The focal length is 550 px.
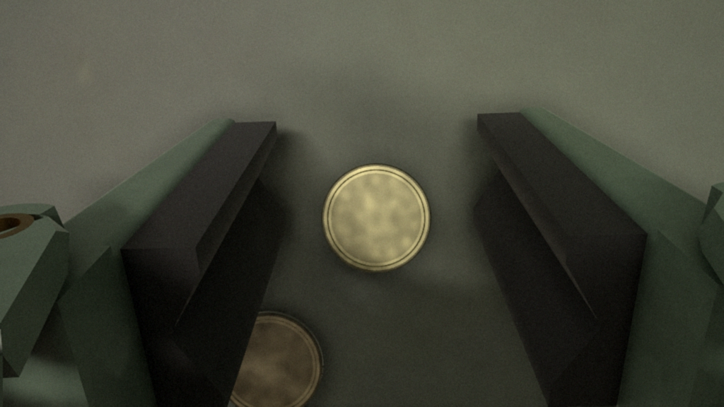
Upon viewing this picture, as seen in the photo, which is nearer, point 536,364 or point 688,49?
point 536,364

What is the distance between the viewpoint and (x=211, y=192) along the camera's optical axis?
0.067m

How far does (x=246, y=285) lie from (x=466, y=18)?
0.070 m

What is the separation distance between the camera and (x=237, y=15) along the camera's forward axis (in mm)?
113

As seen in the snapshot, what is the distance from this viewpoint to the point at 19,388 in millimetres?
46

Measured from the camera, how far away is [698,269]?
4.4 cm

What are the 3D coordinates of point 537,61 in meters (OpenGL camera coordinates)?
(0.036, 0.029, -0.112)

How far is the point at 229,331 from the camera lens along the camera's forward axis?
69 mm

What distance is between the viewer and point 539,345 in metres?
0.065

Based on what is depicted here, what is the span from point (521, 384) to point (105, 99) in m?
0.106

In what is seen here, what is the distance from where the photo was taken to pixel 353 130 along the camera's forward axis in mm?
113

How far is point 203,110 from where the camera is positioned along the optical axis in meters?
0.114

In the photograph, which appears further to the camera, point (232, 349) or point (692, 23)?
point (692, 23)

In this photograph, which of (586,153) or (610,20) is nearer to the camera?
(586,153)

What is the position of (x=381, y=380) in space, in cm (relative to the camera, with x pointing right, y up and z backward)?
(0.4, -3.8, -11.6)

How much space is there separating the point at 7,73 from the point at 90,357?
0.306ft

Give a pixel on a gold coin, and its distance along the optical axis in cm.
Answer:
(368, 216), 11.2 cm
